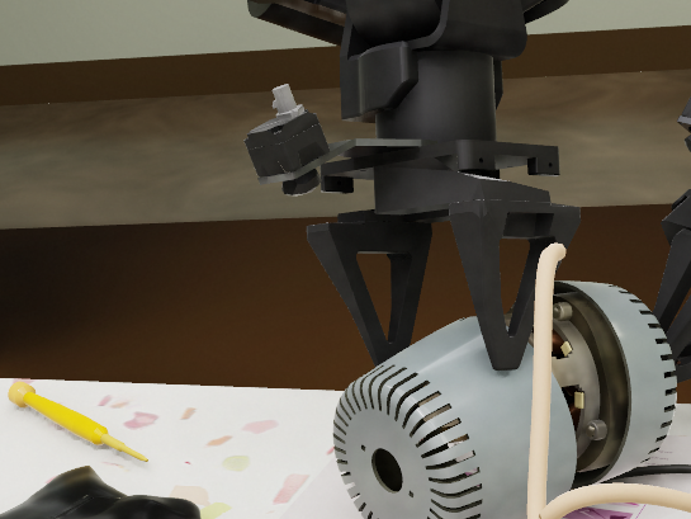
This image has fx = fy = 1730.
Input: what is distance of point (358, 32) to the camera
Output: 82.2cm
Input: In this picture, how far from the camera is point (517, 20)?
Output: 80.0cm
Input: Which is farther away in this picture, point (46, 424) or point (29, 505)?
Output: point (46, 424)
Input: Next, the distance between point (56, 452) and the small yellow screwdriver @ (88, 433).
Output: 2.1cm
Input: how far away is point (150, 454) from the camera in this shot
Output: 94.9cm
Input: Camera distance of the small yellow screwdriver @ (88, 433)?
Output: 96.4cm
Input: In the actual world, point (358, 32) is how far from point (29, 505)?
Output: 28.7cm
